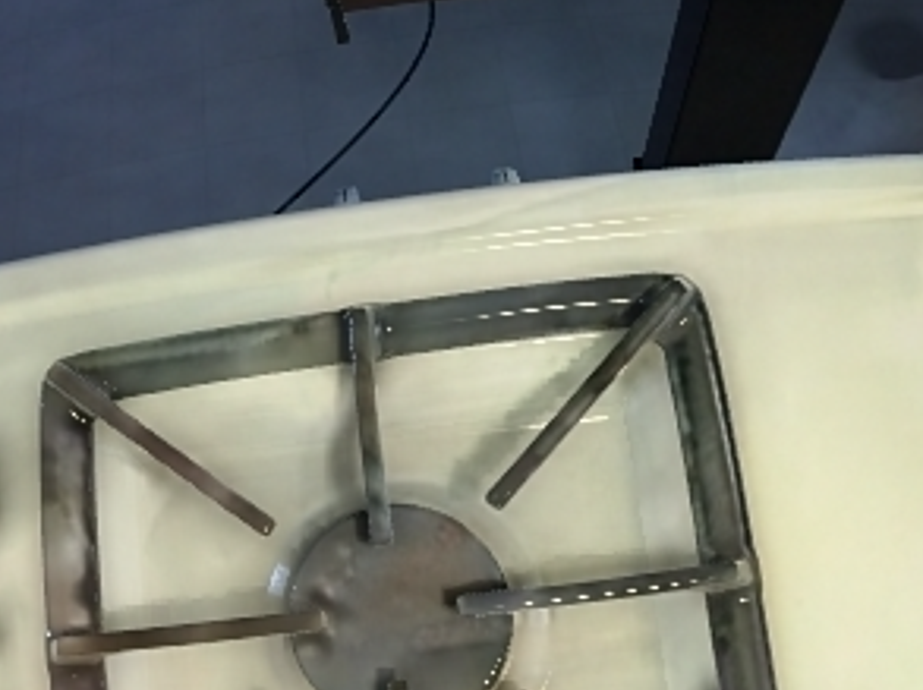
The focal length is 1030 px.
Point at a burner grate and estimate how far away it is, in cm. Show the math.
Position in the image: (70, 669)
Edge pixels: (47, 664), (761, 583)
Span in pixels = √((761 - 47)² + (664 - 583)²) = 719 px
True span ≈ 25.4 cm
Distance = focal length × true span / span in pixels = 1030 × 25.4 / 719 = 36.4 cm
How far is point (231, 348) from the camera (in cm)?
37.9
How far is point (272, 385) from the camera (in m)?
0.385
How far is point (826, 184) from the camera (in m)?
0.378
